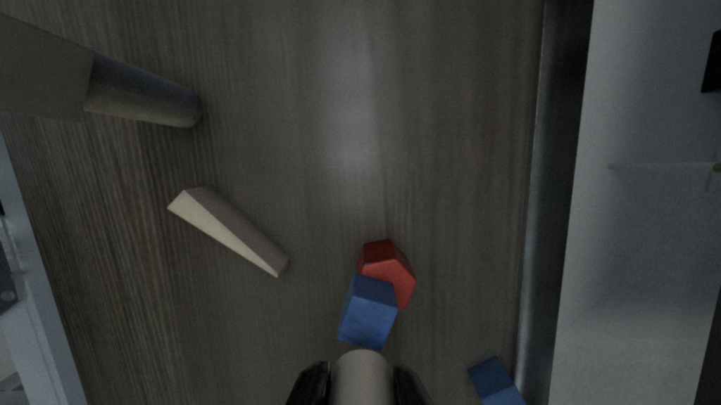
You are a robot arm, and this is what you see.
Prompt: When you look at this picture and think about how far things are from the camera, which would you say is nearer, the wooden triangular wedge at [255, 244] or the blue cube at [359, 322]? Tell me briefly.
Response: The closer one is the blue cube.

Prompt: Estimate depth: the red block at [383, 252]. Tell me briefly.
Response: I'd say 0.173 metres.

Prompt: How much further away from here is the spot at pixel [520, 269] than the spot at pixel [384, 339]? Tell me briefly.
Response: Around 0.061 metres deeper.

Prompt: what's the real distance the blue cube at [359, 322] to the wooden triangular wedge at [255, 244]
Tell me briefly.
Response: That's roughly 0.098 metres.

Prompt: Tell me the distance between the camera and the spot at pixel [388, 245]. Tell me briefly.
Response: 0.183 metres or so.

